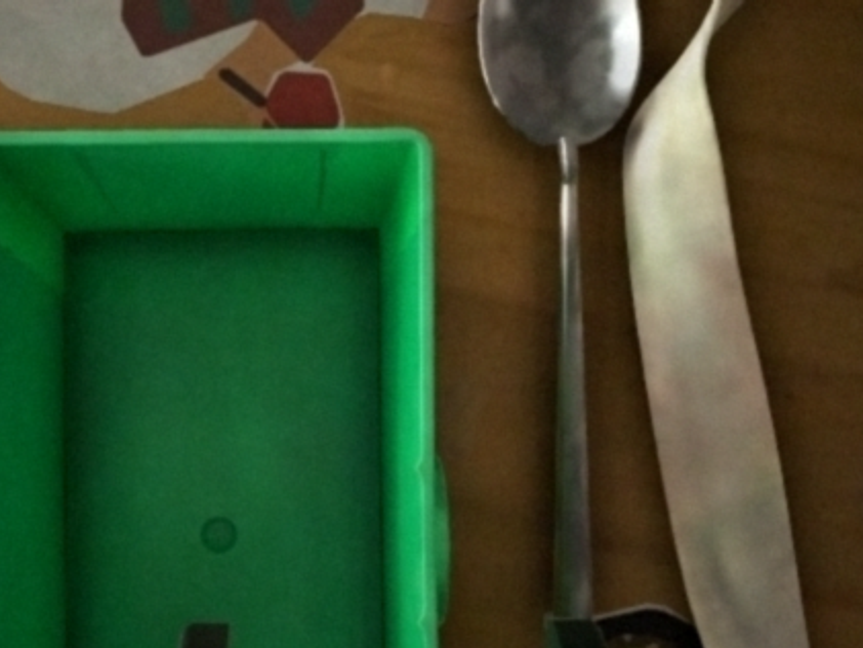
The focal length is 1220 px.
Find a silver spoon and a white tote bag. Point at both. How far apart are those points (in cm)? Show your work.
Silver spoon: at (583, 54), depth ≈ 26.2 cm
White tote bag: at (712, 515), depth ≈ 25.6 cm
Difference across the image ≈ 10.1 cm
Depth difference = 26.2 - 25.6 = 0.6 cm
Straight-line distance = sqrt(difference across the image^2 + depth difference^2) = sqrt(10.1^2 + 0.6^2) = 10.1 cm
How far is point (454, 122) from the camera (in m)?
0.265
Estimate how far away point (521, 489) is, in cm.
26.2
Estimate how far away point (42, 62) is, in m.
0.265
